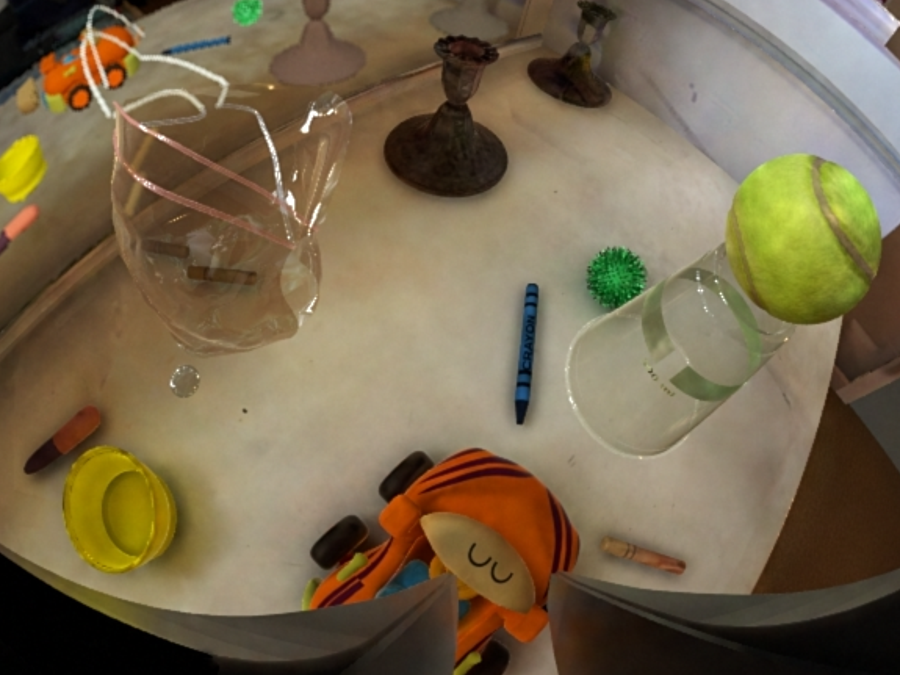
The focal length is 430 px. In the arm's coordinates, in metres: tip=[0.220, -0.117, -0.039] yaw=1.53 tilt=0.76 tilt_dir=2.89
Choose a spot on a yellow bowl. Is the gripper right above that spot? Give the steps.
Yellow bowl: pixel (111, 498)
Spot straight below the gripper: (466, 569)
Offset right in the picture ≈ -0.176 m
Offset up in the picture ≈ 0.001 m
Picture right, in the arm's axes = (cos(yaw), sin(yaw)) = (cos(1.53), sin(1.53)) = (0.041, 0.999)
Picture up, in the arm's axes = (-sin(yaw), cos(yaw)) = (-0.999, 0.041)
Move = offset right × picture right + offset up × picture up = -0.176 × (0.041, 0.999) + 0.001 × (-0.999, 0.041) = (-0.008, -0.176) m
Goal = tip + move = (0.220, -0.117) + (-0.008, -0.176) = (0.212, -0.293) m
Length of the move = √((-0.008)² + (-0.176)²) = 0.176 m
Lined up (within 0.02 m)? 0.176 ≥ 0.02, so no
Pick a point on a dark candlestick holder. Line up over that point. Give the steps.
Dark candlestick holder: pixel (454, 169)
Spot straight below the gripper: (466, 569)
Offset right in the picture ≈ -0.004 m
Offset up in the picture ≈ 0.238 m
Picture right, in the arm's axes = (cos(yaw), sin(yaw)) = (cos(1.53), sin(1.53)) = (0.041, 0.999)
Picture up, in the arm's axes = (-sin(yaw), cos(yaw)) = (-0.999, 0.041)
Move = offset right × picture right + offset up × picture up = -0.004 × (0.041, 0.999) + 0.238 × (-0.999, 0.041) = (-0.238, 0.006) m
Goal = tip + move = (0.220, -0.117) + (-0.238, 0.006) = (-0.018, -0.111) m
Length of the move = √((-0.238)² + 0.006²) = 0.238 m
Lined up before moving (within 0.02 m)? 0.238 ≥ 0.02, so no
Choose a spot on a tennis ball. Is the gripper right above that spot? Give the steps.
Tennis ball: pixel (780, 246)
Spot straight below the gripper: (466, 569)
Offset right in the picture ≈ 0.087 m
Offset up in the picture ≈ 0.087 m
Picture right, in the arm's axes = (cos(yaw), sin(yaw)) = (cos(1.53), sin(1.53)) = (0.041, 0.999)
Picture up, in the arm's axes = (-sin(yaw), cos(yaw)) = (-0.999, 0.041)
Move = offset right × picture right + offset up × picture up = 0.087 × (0.041, 0.999) + 0.087 × (-0.999, 0.041) = (-0.083, 0.090) m
Goal = tip + move = (0.220, -0.117) + (-0.083, 0.090) = (0.137, -0.027) m
Length of the move = √((-0.083)² + 0.090²) = 0.122 m
Lined up (within 0.02 m)? 0.122 ≥ 0.02, so no
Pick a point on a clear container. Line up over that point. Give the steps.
Clear container: pixel (640, 414)
Spot straight below the gripper: (466, 569)
Offset right in the picture ≈ 0.090 m
Offset up in the picture ≈ 0.066 m
Picture right, in the arm's axes = (cos(yaw), sin(yaw)) = (cos(1.53), sin(1.53)) = (0.041, 0.999)
Picture up, in the arm's axes = (-sin(yaw), cos(yaw)) = (-0.999, 0.041)
Move = offset right × picture right + offset up × picture up = 0.090 × (0.041, 0.999) + 0.066 × (-0.999, 0.041) = (-0.062, 0.093) m
Goal = tip + move = (0.220, -0.117) + (-0.062, 0.093) = (0.158, -0.024) m
Length of the move = √((-0.062)² + 0.093²) = 0.112 m
Lined up before moving (within 0.02 m)? 0.112 ≥ 0.02, so no
